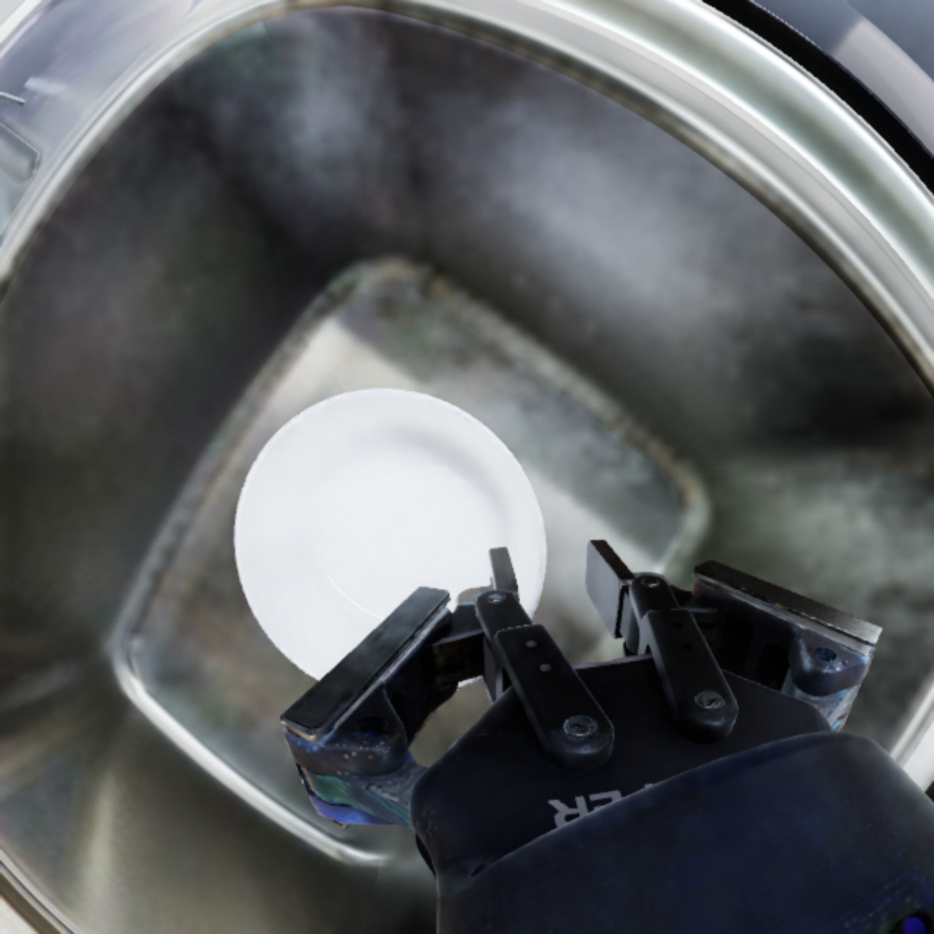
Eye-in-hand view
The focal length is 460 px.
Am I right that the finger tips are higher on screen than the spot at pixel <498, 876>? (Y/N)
Y.
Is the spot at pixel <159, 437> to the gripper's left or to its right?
left
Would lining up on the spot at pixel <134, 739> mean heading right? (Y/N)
N.
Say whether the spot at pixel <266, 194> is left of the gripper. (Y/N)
Y.
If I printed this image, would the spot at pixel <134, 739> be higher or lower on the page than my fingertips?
Lower.
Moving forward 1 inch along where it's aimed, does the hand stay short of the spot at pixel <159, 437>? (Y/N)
Y.
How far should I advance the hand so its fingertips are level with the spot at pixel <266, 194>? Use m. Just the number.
0.021
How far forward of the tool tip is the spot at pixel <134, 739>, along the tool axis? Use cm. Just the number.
1.8
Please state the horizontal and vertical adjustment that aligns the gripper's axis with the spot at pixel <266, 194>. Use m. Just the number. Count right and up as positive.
-0.114, 0.152
